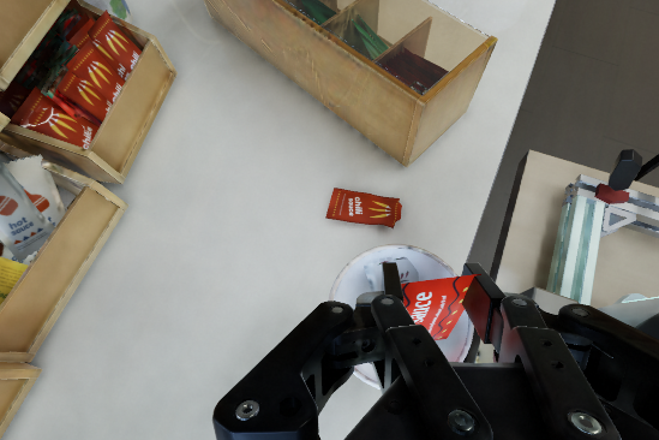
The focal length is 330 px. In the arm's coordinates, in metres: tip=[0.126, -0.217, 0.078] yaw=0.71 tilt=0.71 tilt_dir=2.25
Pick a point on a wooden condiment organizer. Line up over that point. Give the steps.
Wooden condiment organizer: pixel (59, 266)
Spot straight below the gripper: (401, 310)
Offset right in the image ≈ -0.301 m
Offset up in the image ≈ 0.040 m
Image right, in the arm's axes = (cos(yaw), sin(yaw)) = (cos(0.71), sin(0.71)) = (0.758, 0.652)
Image up, in the arm's axes = (-sin(yaw), cos(yaw)) = (-0.652, 0.758)
Move = offset right × image right + offset up × image up = -0.301 × (0.758, 0.652) + 0.040 × (-0.652, 0.758) = (-0.254, -0.166) m
Goal = tip + move = (0.126, -0.217) + (-0.254, -0.166) = (-0.128, -0.383) m
Distance to move = √((-0.254)² + (-0.166)²) = 0.303 m
Lined up before moving (within 0.02 m)? 0.303 ≥ 0.02, so no
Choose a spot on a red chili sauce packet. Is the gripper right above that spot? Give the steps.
Red chili sauce packet: pixel (36, 97)
Spot straight below the gripper: (401, 310)
Offset right in the image ≈ -0.333 m
Offset up in the image ≈ 0.186 m
Image right, in the arm's axes = (cos(yaw), sin(yaw)) = (cos(0.71), sin(0.71)) = (0.758, 0.652)
Image up, in the arm's axes = (-sin(yaw), cos(yaw)) = (-0.652, 0.758)
Move = offset right × image right + offset up × image up = -0.333 × (0.758, 0.652) + 0.186 × (-0.652, 0.758) = (-0.374, -0.076) m
Goal = tip + move = (0.126, -0.217) + (-0.374, -0.076) = (-0.248, -0.293) m
Distance to move = √((-0.374)² + (-0.076)²) = 0.382 m
Lined up (within 0.02 m)? 0.382 ≥ 0.02, so no
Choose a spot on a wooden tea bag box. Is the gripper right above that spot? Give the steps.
Wooden tea bag box: pixel (327, 18)
Spot straight below the gripper: (401, 310)
Offset right in the image ≈ -0.067 m
Offset up in the image ≈ 0.271 m
Image right, in the arm's axes = (cos(yaw), sin(yaw)) = (cos(0.71), sin(0.71)) = (0.758, 0.652)
Image up, in the arm's axes = (-sin(yaw), cos(yaw)) = (-0.652, 0.758)
Move = offset right × image right + offset up × image up = -0.067 × (0.758, 0.652) + 0.271 × (-0.652, 0.758) = (-0.227, 0.162) m
Goal = tip + move = (0.126, -0.217) + (-0.227, 0.162) = (-0.101, -0.055) m
Distance to move = √((-0.227)² + 0.162²) = 0.279 m
Lined up (within 0.02 m)? 0.279 ≥ 0.02, so no
